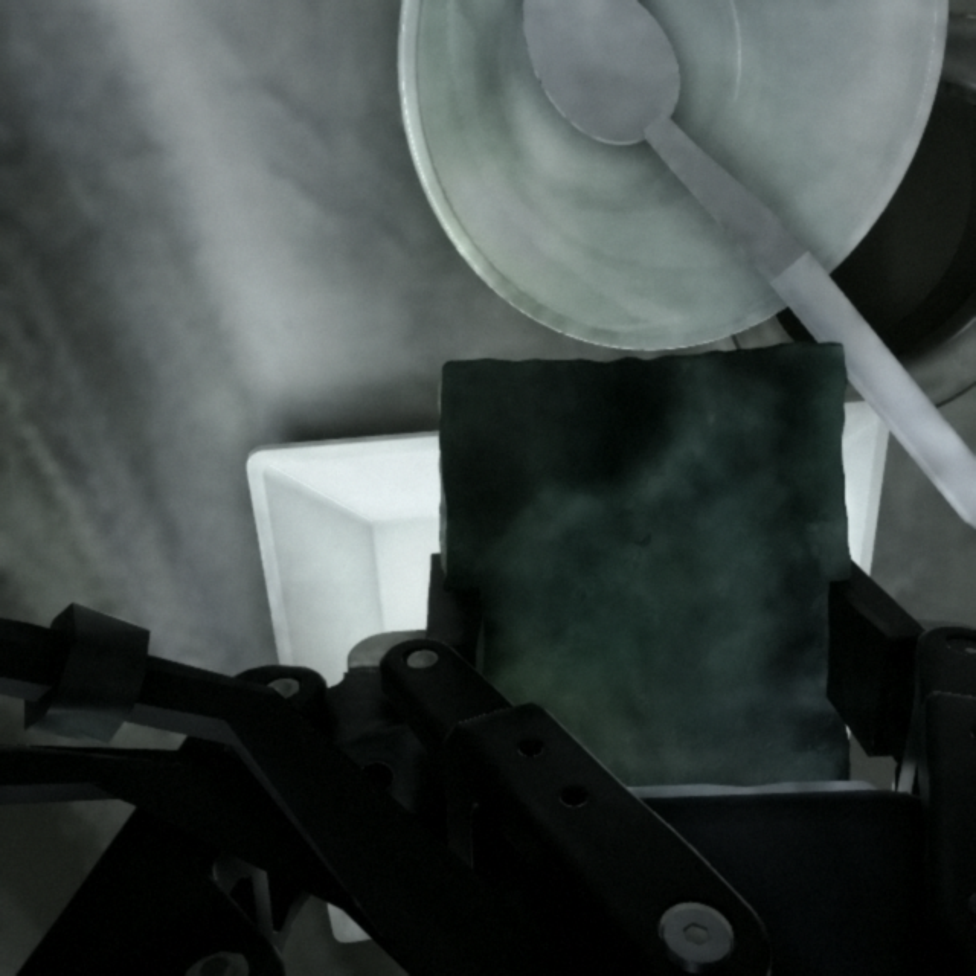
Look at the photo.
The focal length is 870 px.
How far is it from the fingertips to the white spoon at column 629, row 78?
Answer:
4.9 inches.
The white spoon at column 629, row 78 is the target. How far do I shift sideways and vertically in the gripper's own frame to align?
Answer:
0.4 inches right, 3.9 inches up.
